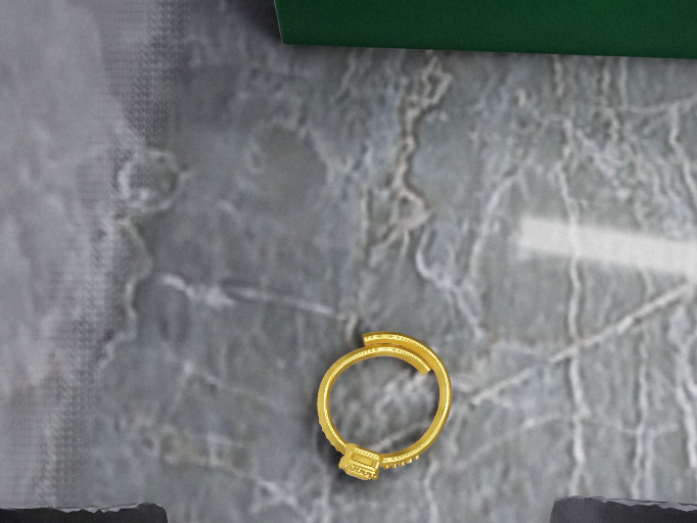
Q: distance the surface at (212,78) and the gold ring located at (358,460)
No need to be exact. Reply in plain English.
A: ~7 centimeters
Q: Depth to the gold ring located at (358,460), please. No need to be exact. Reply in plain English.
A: Somewhere near 13 centimeters.
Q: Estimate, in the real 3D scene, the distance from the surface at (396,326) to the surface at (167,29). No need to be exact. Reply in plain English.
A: I get 7 centimeters.
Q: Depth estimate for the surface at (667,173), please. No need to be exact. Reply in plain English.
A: It's roughly 15 centimeters from the lens.
